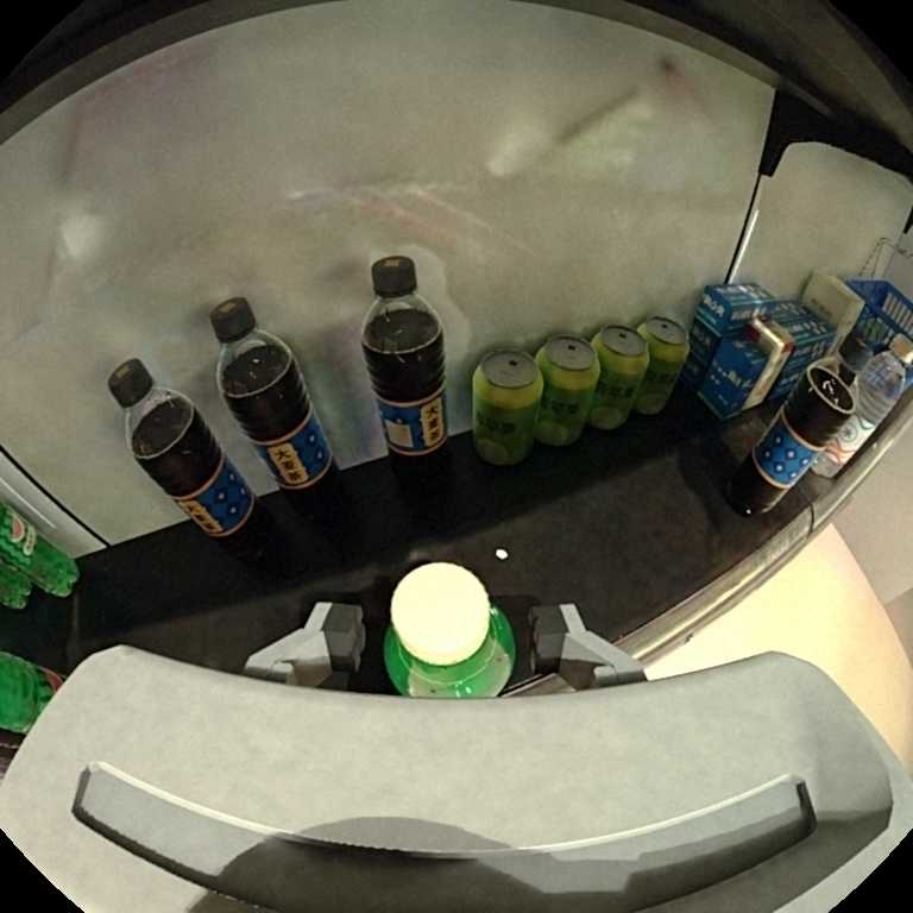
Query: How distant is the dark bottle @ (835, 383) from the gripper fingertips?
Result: 35.5 centimetres
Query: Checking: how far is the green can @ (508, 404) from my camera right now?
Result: 35.4 centimetres
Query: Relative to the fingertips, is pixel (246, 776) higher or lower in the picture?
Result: lower
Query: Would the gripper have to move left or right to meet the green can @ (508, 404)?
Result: right
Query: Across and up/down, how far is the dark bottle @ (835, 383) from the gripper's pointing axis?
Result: right: 32.0 centimetres, up: 8.6 centimetres
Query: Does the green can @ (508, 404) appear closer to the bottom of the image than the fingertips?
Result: no
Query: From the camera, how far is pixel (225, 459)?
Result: 28.9 centimetres
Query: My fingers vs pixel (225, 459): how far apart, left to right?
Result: left: 18.2 centimetres
